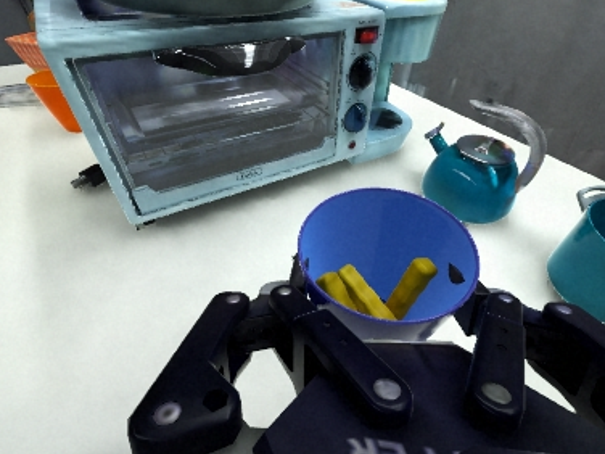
Operator: Which sits closer to the camera, the yellow fry at 403,298 or the teal kettle at 459,174, in this frame?
Robot: yellow fry
Operator: Compute the depth of the light blue toaster oven at 189,82 in camera coordinates. Measure in millimetres.
Robot: 294
Operator: Give me the depth of the kettle lid at 491,153. Measure in millimetres.
Robot: 367
Operator: Measure the kettle lid at 491,153 to the teal kettle at 459,174, straight line. Measure in millimetres.
Robot: 43
Operator: Looking at this photo, is the point at 449,427 or the point at 224,356 farther from where the picture was taken?
Robot: point at 224,356
